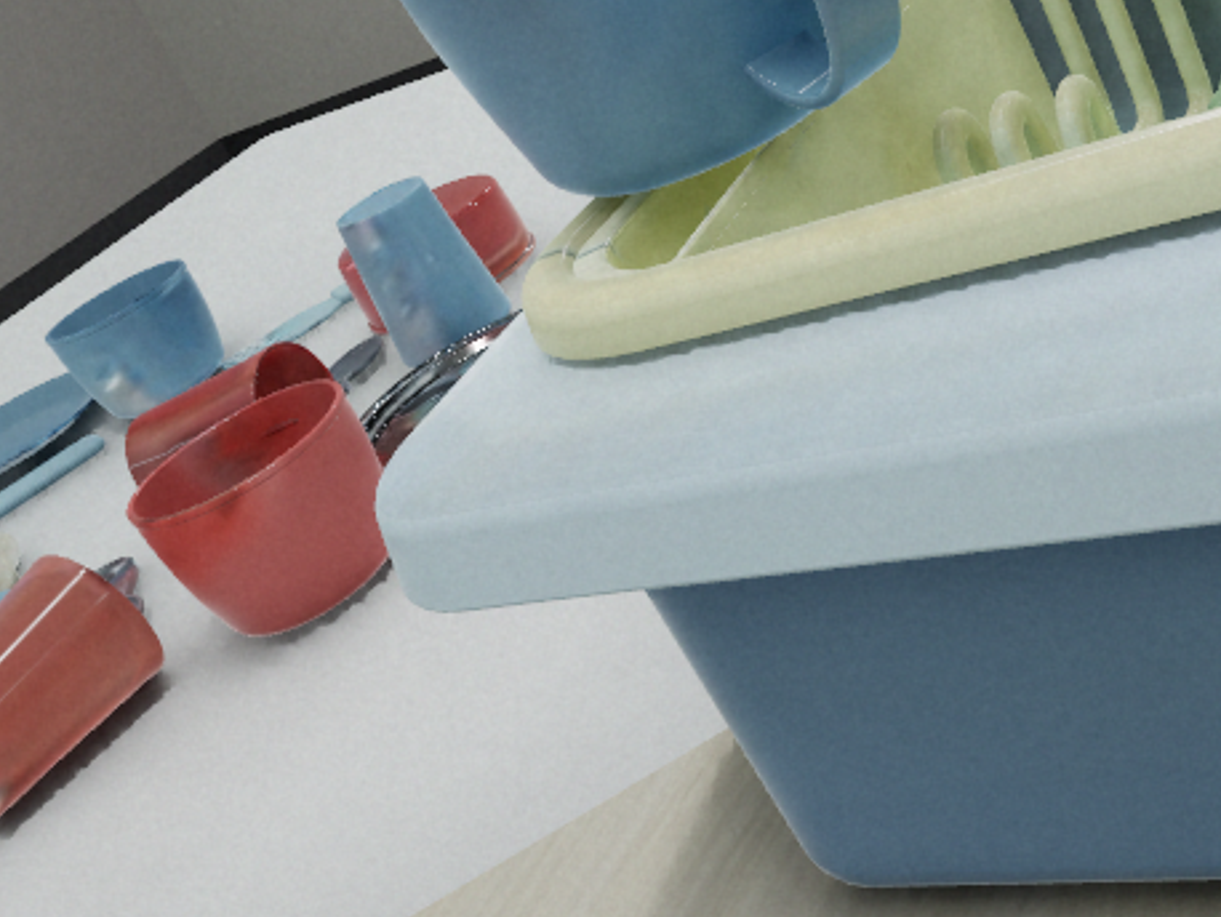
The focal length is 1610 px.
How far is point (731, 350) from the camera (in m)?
0.169
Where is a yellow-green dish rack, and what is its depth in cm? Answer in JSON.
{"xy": [649, 278], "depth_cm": 17.5}
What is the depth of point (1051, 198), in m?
0.150
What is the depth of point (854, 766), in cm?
20.0
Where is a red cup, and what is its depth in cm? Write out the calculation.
Location: (251, 550)
Edge pixels: (178, 579), (372, 450)
Span in pixels = √((372 − 178)² + (579 − 450)²) = 233 px
Actual span ≈ 5.4 cm
Depth = focal length × actual span / span in pixels = 1610 × 5.4 / 233 = 37.3 cm
